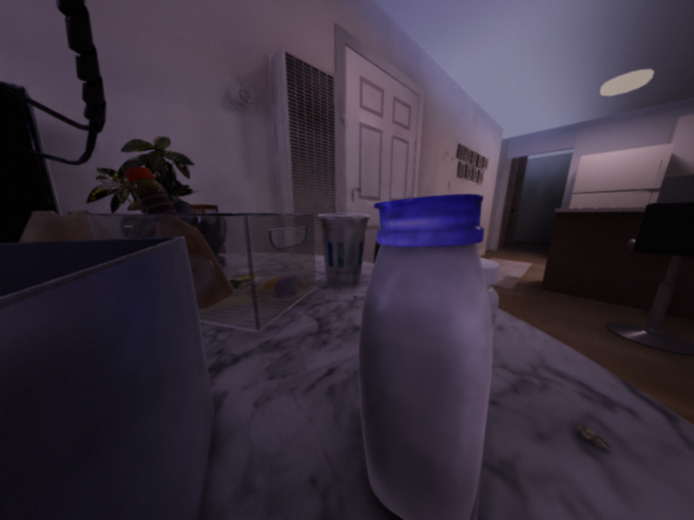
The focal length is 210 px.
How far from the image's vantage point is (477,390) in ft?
0.198

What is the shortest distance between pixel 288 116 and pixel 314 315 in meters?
1.268

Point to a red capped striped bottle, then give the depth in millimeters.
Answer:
(148, 197), 236 millimeters

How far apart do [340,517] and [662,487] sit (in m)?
0.156

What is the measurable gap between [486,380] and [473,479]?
0.118 feet

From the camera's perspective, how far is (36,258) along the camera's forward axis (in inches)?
3.45

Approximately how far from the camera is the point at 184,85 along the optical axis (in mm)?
961

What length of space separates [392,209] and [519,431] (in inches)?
6.28

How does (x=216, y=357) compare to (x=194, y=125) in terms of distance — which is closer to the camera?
(x=216, y=357)

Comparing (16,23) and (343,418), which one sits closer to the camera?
(343,418)

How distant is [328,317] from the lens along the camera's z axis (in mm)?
264

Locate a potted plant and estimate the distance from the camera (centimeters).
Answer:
[99,191], 62.4 centimeters

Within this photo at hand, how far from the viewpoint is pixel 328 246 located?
36.6 centimetres

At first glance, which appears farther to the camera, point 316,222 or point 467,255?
point 316,222

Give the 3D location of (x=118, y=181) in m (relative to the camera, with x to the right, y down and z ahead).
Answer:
(-0.744, -0.255, 0.673)

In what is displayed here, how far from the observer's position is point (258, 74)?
114.9 cm

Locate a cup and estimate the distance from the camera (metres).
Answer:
(350, 232), 0.349 metres

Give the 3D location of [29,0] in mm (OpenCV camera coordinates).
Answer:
(-1052, -860, 683)

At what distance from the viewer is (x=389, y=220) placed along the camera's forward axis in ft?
0.251

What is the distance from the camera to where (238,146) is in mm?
1140

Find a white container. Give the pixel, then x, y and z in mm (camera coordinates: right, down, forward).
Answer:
(409, 454), at (21, 64, 68)
